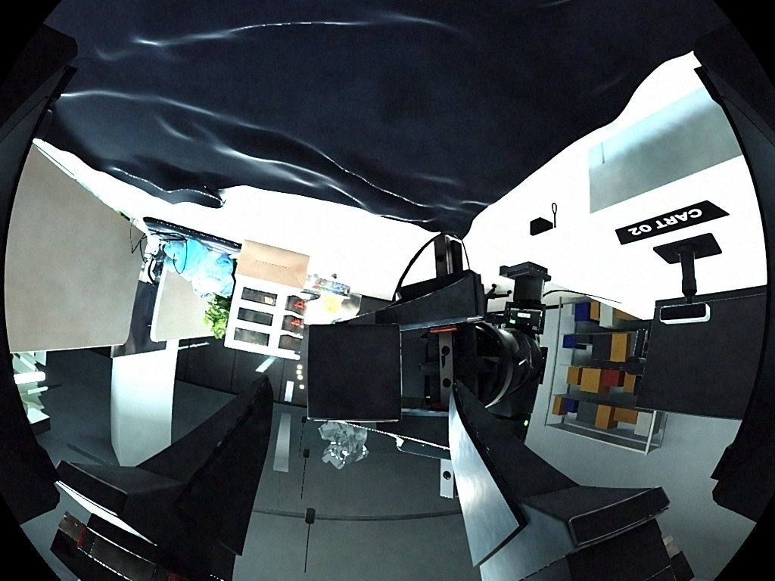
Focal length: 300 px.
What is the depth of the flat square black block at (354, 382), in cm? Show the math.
True size ≈ 3.9 cm
Edges: (354, 323), (354, 421)
Size in the image = 421 - 323 = 98 px
Depth = focal length × true size / size in the image = 300 × 3.9 / 98 = 11.9 cm
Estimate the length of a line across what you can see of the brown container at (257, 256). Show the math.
True size ≈ 10.0 cm
Edges: (268, 285), (278, 246)
Size in the image = √((278 - 268)² + (285 - 246)²) = 40 px
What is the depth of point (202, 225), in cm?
59.4
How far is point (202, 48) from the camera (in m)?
0.139
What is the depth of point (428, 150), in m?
0.254
